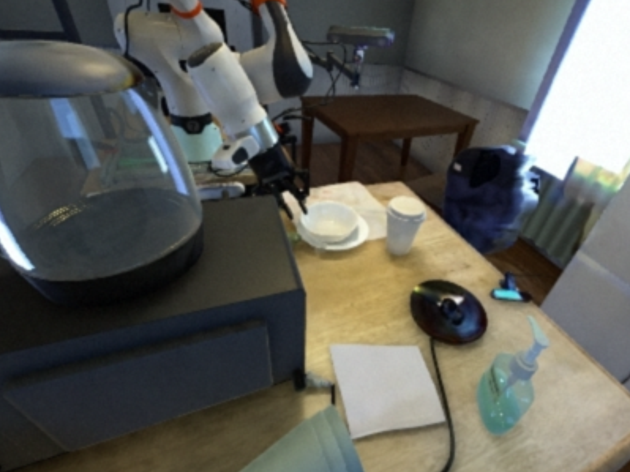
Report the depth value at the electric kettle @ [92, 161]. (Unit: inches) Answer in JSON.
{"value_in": 9.8}
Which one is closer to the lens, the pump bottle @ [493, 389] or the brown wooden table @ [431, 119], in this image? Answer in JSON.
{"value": "pump bottle"}
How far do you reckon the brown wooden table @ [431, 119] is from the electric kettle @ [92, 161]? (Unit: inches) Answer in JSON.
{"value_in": 91.8}
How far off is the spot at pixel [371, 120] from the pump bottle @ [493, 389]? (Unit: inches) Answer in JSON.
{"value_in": 76.2}
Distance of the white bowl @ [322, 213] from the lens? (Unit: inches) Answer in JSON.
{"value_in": 30.3}
